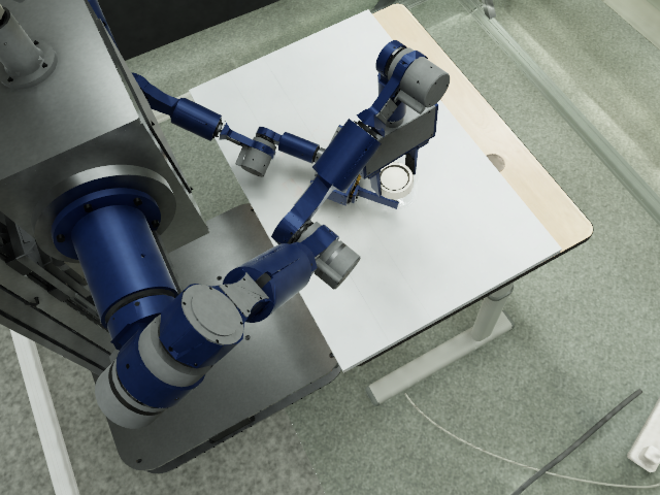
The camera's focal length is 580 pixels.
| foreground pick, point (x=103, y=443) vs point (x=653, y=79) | point (x=103, y=443) |
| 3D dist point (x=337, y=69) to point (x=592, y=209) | 0.98 meters |
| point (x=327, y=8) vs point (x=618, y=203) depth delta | 0.52 meters |
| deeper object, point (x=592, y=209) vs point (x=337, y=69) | point (x=592, y=209) |
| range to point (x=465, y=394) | 1.63 meters |
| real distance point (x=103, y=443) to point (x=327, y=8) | 1.79 meters |
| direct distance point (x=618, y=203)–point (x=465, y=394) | 0.81 meters |
